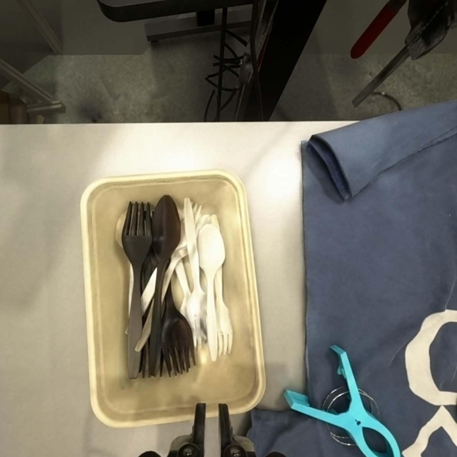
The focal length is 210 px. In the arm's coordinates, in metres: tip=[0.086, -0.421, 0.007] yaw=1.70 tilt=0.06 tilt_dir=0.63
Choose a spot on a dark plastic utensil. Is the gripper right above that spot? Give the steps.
Dark plastic utensil: at (161, 245)
Going straight down, the gripper lands at: (209, 360)
Error right in the image: about -0.050 m
Error up in the image: about 0.127 m
Image right, in the arm's axes = (cos(yaw), sin(yaw)) = (cos(1.70), sin(1.70)) = (-0.129, 0.992)
Image up, in the arm's axes = (-sin(yaw), cos(yaw)) = (-0.992, -0.129)
Move = error right * image right + error up * image up = -0.050 * (-0.129, 0.992) + 0.127 * (-0.992, -0.129) = (-0.120, -0.066) m
New position = tip + move = (0.086, -0.421) + (-0.120, -0.066) = (-0.034, -0.487) m
Distance to move = sqrt((-0.120)^2 + (-0.066)^2) = 0.137 m
Lined up (within 0.02 m)? 0.137 >= 0.02, so no
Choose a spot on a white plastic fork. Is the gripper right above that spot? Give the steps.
White plastic fork: at (194, 308)
Going straight down, the gripper lands at: (209, 360)
Error right in the image: about -0.015 m
Error up in the image: about 0.059 m
Image right, in the arm's axes = (cos(yaw), sin(yaw)) = (cos(1.70), sin(1.70)) = (-0.129, 0.992)
Image up, in the arm's axes = (-sin(yaw), cos(yaw)) = (-0.992, -0.129)
Move = error right * image right + error up * image up = -0.015 * (-0.129, 0.992) + 0.059 * (-0.992, -0.129) = (-0.057, -0.022) m
New position = tip + move = (0.086, -0.421) + (-0.057, -0.022) = (0.029, -0.443) m
Distance to move = sqrt((-0.057)^2 + (-0.022)^2) = 0.061 m
Lined up (within 0.02 m)? 0.061 >= 0.02, so no
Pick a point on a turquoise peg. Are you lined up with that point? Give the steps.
Turquoise peg: at (352, 412)
Going straight down, the gripper lands at: (209, 360)
Error right in the image: about 0.143 m
Error up in the image: about -0.043 m
Image right, in the arm's axes = (cos(yaw), sin(yaw)) = (cos(1.70), sin(1.70)) = (-0.129, 0.992)
Image up, in the arm's axes = (-sin(yaw), cos(yaw)) = (-0.992, -0.129)
Move = error right * image right + error up * image up = 0.143 * (-0.129, 0.992) + (-0.043) * (-0.992, -0.129) = (0.024, 0.147) m
New position = tip + move = (0.086, -0.421) + (0.024, 0.147) = (0.110, -0.274) m
Distance to move = sqrt(0.024^2 + 0.147^2) = 0.149 m
Lined up (within 0.02 m)? 0.149 >= 0.02, so no
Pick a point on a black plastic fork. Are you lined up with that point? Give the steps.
Black plastic fork: at (135, 245)
Going straight down, the gripper lands at: (209, 360)
Error right in the image: about -0.073 m
Error up in the image: about 0.126 m
Image right, in the arm's axes = (cos(yaw), sin(yaw)) = (cos(1.70), sin(1.70)) = (-0.129, 0.992)
Image up, in the arm's axes = (-sin(yaw), cos(yaw)) = (-0.992, -0.129)
Move = error right * image right + error up * image up = -0.073 * (-0.129, 0.992) + 0.126 * (-0.992, -0.129) = (-0.116, -0.089) m
New position = tip + move = (0.086, -0.421) + (-0.116, -0.089) = (-0.030, -0.510) m
Distance to move = sqrt((-0.116)^2 + (-0.089)^2) = 0.146 m
Lined up (within 0.02 m)? 0.146 >= 0.02, so no
